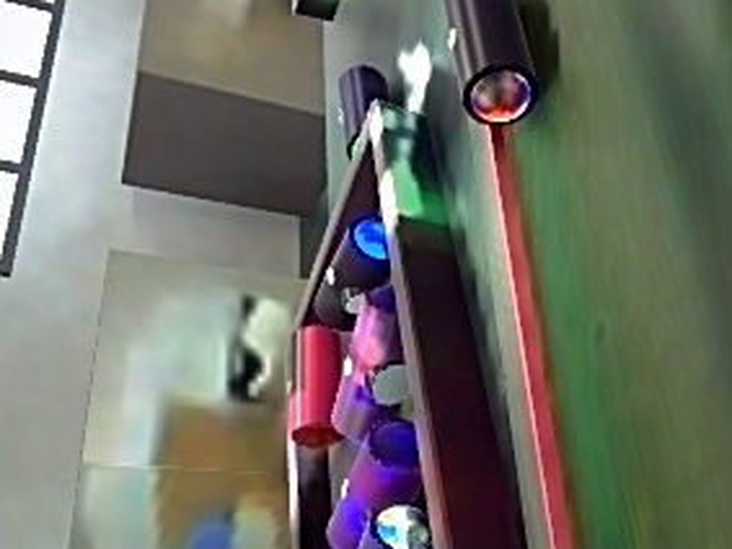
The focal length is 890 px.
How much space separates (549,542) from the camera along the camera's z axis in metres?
0.400

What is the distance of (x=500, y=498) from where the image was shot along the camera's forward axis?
0.460 m

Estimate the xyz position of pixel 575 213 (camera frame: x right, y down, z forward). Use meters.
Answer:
(0.107, -0.031, 0.447)

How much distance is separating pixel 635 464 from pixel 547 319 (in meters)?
0.116

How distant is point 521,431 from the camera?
0.447m

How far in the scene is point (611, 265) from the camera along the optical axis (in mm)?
404

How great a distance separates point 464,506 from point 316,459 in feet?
1.174

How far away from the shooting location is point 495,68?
0.495 metres

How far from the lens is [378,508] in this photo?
0.524m

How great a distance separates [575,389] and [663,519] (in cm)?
9.6

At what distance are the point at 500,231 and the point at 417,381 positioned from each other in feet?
0.322

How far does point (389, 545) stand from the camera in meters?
0.500

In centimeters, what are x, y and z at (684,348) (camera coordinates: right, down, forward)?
(12.6, 2.9, 33.8)

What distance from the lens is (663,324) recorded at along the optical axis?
1.165 feet

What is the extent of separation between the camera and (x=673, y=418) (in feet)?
1.107

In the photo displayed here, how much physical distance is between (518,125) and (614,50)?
0.107 meters

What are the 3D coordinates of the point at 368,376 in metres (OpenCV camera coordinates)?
(0.003, 0.067, 0.589)

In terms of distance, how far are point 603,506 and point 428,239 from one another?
0.852 ft
